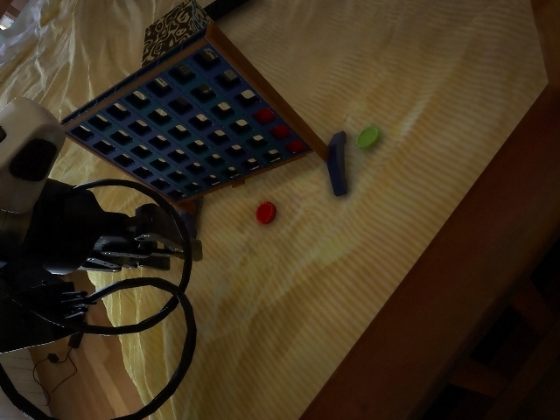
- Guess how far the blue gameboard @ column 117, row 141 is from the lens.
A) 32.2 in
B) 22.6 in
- B
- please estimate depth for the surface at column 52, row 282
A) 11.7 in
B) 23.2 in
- A
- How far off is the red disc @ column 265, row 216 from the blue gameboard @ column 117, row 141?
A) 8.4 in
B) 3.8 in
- A
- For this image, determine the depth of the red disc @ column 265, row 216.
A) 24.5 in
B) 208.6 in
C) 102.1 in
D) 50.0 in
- A
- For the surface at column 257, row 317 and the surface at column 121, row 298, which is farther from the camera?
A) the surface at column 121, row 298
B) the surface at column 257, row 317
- A
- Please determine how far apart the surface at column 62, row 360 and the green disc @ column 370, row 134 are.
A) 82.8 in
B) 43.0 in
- A
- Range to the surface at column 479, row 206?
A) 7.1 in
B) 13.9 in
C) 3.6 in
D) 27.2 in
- B
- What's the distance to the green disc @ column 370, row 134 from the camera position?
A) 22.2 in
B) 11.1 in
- A
